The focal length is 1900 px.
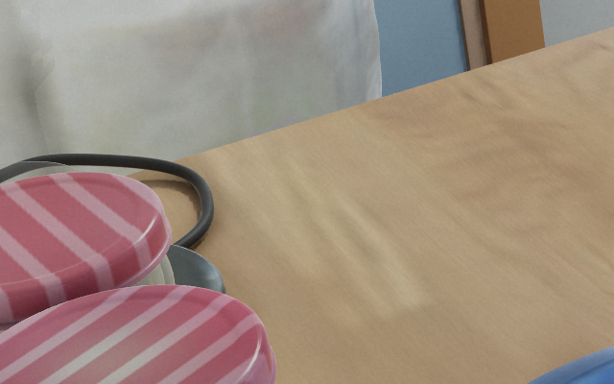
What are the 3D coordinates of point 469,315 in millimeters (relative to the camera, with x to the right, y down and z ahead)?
(74, 56, 868)

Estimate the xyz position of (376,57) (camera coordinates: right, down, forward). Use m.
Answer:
(0.048, -0.094, 1.319)

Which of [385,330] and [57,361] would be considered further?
[385,330]

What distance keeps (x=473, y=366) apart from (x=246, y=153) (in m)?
0.292

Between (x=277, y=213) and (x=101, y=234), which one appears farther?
(x=277, y=213)

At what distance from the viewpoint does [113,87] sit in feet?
3.937

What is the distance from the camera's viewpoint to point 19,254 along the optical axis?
1.827ft

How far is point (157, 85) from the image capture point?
1190mm

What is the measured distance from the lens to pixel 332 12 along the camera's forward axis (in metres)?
1.241

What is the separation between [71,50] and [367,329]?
40.4cm

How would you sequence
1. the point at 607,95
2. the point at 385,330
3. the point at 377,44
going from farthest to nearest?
the point at 377,44, the point at 607,95, the point at 385,330

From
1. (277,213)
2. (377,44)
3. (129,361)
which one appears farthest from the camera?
(377,44)

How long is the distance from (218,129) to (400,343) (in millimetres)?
371

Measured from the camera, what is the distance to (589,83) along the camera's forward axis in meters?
1.086

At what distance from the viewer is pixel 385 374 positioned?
0.833 meters

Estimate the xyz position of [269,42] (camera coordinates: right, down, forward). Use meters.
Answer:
(-0.024, -0.093, 1.189)

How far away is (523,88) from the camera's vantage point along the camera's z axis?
3.593ft

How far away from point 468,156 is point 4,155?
1.255 ft

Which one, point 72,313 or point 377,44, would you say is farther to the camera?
point 377,44

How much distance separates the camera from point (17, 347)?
0.505 m

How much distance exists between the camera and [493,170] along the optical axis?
100.3cm

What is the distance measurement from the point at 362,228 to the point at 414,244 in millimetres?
37
